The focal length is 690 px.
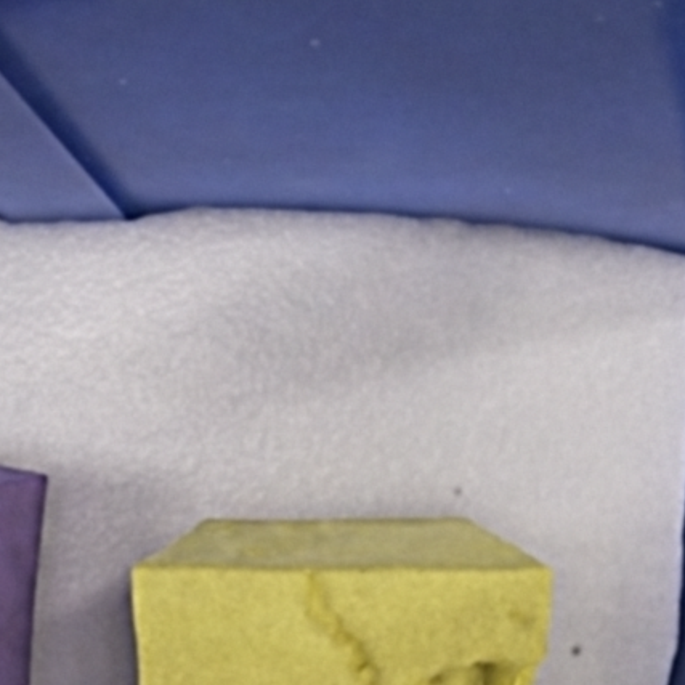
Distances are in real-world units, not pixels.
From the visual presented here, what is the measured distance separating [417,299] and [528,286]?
2.6 cm

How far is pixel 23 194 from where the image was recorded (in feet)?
0.45

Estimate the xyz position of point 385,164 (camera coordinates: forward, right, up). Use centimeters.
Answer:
(13.0, 0.8, 3.4)

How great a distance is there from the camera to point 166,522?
0.479ft

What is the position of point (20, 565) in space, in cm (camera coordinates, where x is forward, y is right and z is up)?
(13.3, -7.1, -4.7)

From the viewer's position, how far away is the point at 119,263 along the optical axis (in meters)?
0.15

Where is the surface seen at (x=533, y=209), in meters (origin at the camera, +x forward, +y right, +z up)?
(0.147, 0.042, 0.030)

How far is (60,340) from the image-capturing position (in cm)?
15.1

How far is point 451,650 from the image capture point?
3.44 inches

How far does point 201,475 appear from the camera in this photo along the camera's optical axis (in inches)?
5.81

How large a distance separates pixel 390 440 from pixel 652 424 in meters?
0.06

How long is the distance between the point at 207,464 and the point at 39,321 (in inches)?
2.09

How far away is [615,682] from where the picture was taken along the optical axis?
0.468ft

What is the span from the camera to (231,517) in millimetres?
146

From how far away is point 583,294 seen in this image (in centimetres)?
15.5

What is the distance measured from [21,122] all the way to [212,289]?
0.06 metres
